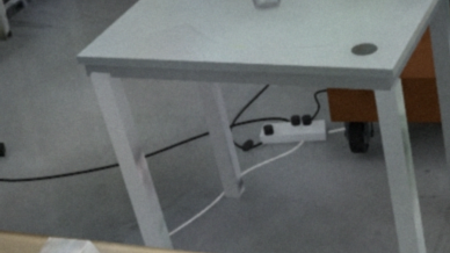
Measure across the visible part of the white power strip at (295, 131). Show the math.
Actual size ≈ 22.6 cm
Edge pixels: (260, 134), (325, 129)
Size in pixels = √((325 − 260)² + (134 − 129)²) = 65 px
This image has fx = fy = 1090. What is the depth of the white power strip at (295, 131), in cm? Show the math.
Distance = focal length × actual size / size in pixels = 1090 × 22.6 / 65 = 379.0 cm
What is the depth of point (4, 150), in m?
3.897
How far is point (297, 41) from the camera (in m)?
2.600
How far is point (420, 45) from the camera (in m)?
3.517
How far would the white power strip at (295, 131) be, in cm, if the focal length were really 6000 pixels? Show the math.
Distance = focal length × actual size / size in pixels = 6000 × 22.6 / 65 = 2086.2 cm
